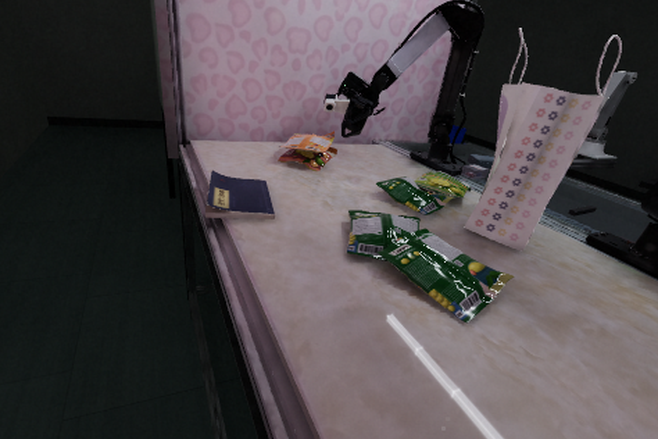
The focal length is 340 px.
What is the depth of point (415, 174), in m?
1.021
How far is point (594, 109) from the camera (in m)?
0.530
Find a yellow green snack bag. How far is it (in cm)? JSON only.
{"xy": [442, 184], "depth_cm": 86.4}
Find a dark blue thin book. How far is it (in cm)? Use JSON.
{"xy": [221, 195], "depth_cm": 67.6}
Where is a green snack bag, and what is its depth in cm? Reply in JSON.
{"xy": [407, 192], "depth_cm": 78.7}
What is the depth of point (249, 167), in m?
0.894
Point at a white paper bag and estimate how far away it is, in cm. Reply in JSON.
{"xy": [530, 139], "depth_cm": 60.1}
